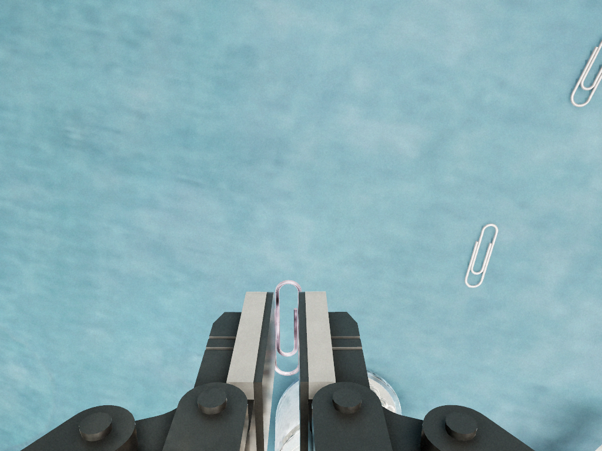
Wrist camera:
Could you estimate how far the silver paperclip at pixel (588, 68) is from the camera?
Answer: 0.196 m.
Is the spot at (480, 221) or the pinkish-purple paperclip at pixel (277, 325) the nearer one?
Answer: The pinkish-purple paperclip at pixel (277, 325).
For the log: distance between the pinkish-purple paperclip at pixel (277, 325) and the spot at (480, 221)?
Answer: 0.113 m.
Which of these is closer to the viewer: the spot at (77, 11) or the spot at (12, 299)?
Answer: The spot at (77, 11).
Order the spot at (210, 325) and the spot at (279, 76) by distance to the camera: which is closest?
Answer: The spot at (279, 76).
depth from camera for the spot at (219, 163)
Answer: 0.208 m.
